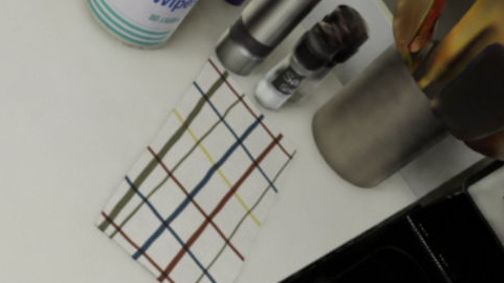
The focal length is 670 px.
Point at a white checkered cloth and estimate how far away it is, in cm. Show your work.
Pixel: (200, 225)
Edge pixels: (148, 145), (260, 224)
Size in pixels = sqrt((260 - 148)^2 + (224 - 145)^2) = 137 px
Actual size: about 14.3 cm
Distance = focal length * actual size / size in pixels = 670 * 14.3 / 137 = 69.9 cm
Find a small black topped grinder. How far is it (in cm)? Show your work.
Pixel: (310, 56)
Edge pixels: (260, 103), (334, 29)
Size in pixels = sqrt((334 - 260)^2 + (103 - 29)^2) = 105 px
Actual size: about 12.5 cm
Distance = focal length * actual size / size in pixels = 670 * 12.5 / 105 = 79.8 cm
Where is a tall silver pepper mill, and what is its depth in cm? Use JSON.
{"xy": [258, 22], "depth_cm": 75.0}
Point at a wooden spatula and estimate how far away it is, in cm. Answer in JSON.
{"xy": [484, 19], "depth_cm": 64.3}
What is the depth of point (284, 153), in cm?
78.6
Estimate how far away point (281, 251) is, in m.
0.707
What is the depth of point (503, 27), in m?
0.640
